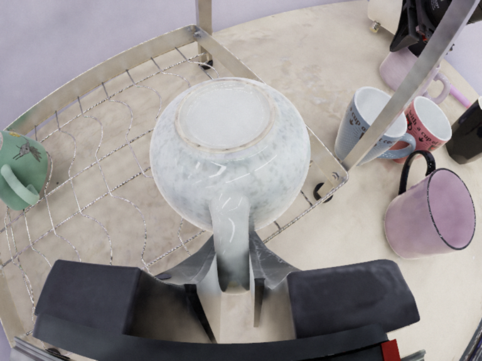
How far must the end effector move forward until its tips are level with the purple cup at pixel <435, 218> (centimetres)? Leave out the unit. Answer: 4.8
lateral offset of the purple cup at pixel <435, 218> from the gripper fingers (centimetres)? Leave out the unit. Positive means right. Answer: +26.2
